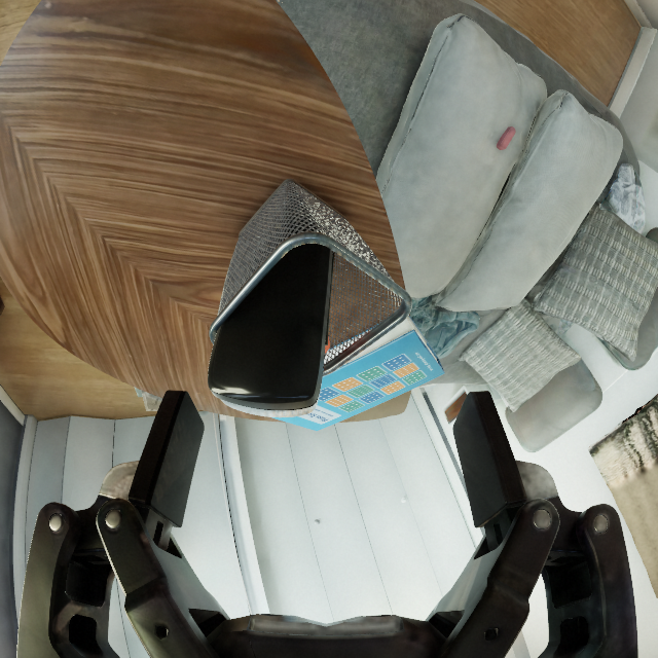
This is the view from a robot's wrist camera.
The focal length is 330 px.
[INFO] the spot at [81, 351] left or right of hand: left
[INFO] forward distance from the jaw tips along the gripper's axis to the spot at [81, 351]: 15.3 centimetres
[INFO] sideways offset of the mesh pen holder at [247, 245] from fingertips: left 5.4 centimetres
[INFO] the spot at [124, 195] depth (from camera): 20.2 centimetres
[INFO] the mesh pen holder at [247, 245] camera depth: 20.8 centimetres
